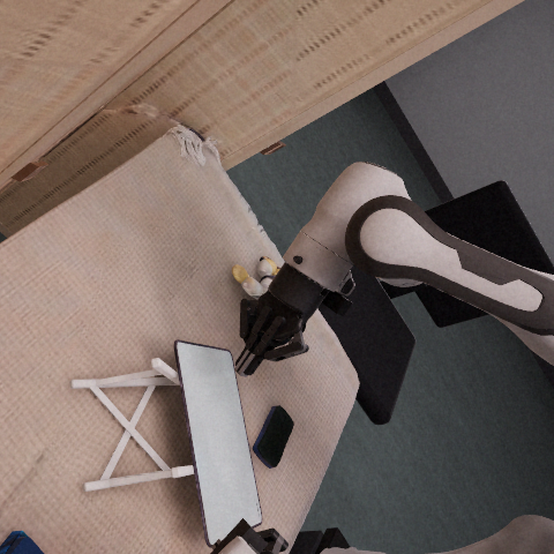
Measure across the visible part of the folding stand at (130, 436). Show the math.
Physical span: about 14.9 cm
Endpoints: (121, 375), (138, 482)
Span in the image = sqrt((138 - 121)^2 + (482 - 375)^2) = 108 px
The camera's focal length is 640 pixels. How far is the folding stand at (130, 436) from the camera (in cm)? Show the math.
Depth = focal length * physical span / span in the image = 640 * 14.9 / 108 = 88.3 cm
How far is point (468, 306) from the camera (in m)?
2.227
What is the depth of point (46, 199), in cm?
162.0
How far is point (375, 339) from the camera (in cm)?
214.8
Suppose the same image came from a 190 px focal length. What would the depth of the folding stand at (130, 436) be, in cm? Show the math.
Depth = focal length * physical span / span in the image = 190 * 14.9 / 108 = 26.2 cm
